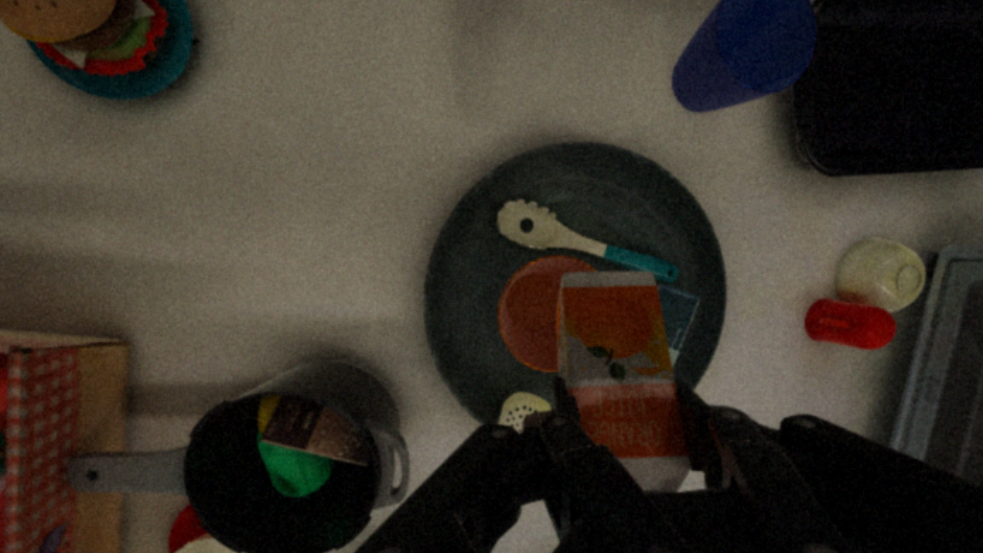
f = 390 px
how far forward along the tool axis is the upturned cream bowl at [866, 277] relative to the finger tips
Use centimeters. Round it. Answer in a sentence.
The remaining forward travel before the fingers are even with the upturned cream bowl at [866, 277] is 22 centimetres.
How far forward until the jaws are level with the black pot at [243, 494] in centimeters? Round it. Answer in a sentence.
Measured along the approach axis, the fingertips are short of the black pot by 9 centimetres.
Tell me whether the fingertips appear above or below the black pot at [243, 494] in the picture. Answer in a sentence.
The fingertips appear above the black pot at [243, 494] in the picture.
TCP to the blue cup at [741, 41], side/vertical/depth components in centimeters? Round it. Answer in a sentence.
For the tool tip to get to the blue cup at [741, 41], move it 14 centimetres right, 22 centimetres up and 20 centimetres forward.
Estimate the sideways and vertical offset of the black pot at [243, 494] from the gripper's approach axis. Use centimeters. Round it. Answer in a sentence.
To center the black pot at [243, 494] on the tool axis, the gripper moves 23 centimetres left and 11 centimetres down.
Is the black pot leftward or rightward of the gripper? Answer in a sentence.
Relative to my fingers, the black pot is on my left.
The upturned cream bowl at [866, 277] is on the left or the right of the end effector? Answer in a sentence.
To bring the tool in line with the upturned cream bowl at [866, 277], nudge it right.
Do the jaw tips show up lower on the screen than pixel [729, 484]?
No.
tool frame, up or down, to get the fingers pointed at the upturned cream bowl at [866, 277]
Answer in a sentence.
To aim directly at the upturned cream bowl at [866, 277], the end effector must shift, in its own frame, up.
